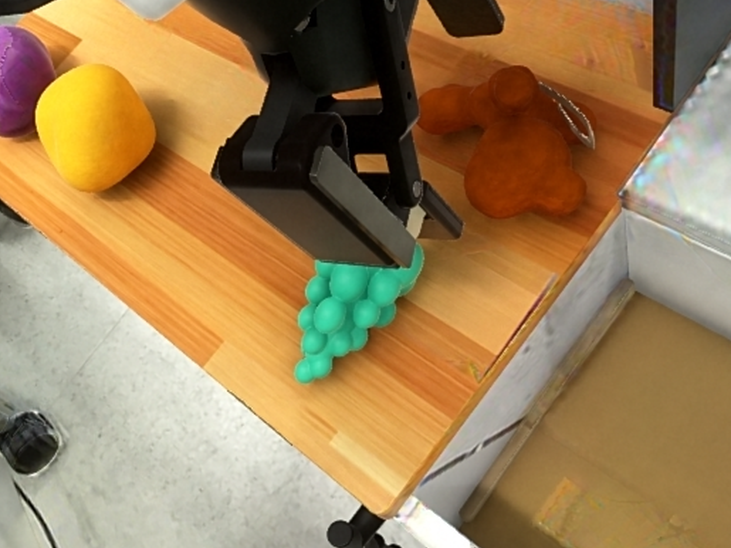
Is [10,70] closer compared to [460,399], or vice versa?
[460,399]

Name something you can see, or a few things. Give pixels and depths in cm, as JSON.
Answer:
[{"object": "lumpy orange toy", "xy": [528, 131], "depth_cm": 31.9}, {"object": "rounded yellow toy", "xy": [84, 100], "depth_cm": 38.2}]

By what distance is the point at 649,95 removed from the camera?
1.153 feet

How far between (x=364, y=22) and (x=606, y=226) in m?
0.167

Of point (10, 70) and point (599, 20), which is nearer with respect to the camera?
point (599, 20)

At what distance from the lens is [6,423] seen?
100.8 cm

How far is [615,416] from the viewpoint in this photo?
394 mm

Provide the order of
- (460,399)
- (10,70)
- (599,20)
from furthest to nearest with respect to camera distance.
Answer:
(10,70) → (599,20) → (460,399)

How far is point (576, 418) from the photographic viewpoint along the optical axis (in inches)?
15.67

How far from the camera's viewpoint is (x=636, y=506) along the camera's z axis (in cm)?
37.6

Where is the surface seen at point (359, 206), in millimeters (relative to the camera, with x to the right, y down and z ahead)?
(-2, -17, 209)

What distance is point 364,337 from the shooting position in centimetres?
33.2

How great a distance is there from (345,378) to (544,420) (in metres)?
0.116

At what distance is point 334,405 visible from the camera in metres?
0.334

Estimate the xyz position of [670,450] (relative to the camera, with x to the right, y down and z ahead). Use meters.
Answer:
(0.136, 0.078, 0.382)

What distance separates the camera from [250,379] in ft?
1.148

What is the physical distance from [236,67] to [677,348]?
10.44 inches

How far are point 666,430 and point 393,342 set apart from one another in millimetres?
140
